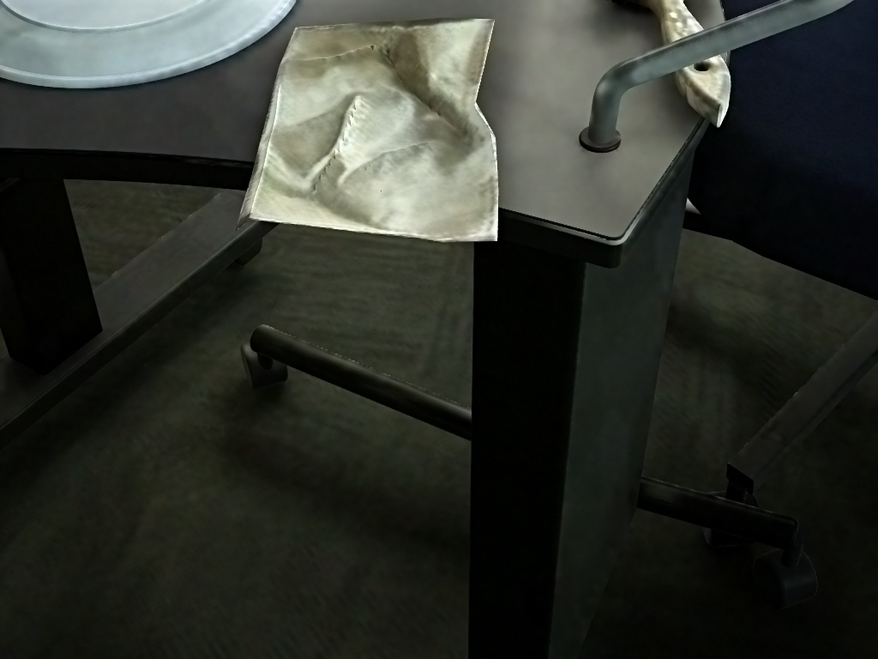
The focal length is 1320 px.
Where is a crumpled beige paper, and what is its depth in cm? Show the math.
Location: (390, 128)
Endpoints: (265, 123), (492, 131)
Size in pixels = sqrt((492 - 265)**2 + (131 - 123)**2) = 227 px
Physical size ~ 10.1 cm
Distance = focal length * physical size / size in pixels = 1320 * 10.1 / 227 = 58.7 cm
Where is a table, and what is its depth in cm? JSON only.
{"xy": [533, 327], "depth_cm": 70.9}
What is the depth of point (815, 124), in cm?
101.3
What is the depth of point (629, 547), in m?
1.27
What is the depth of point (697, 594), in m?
1.23
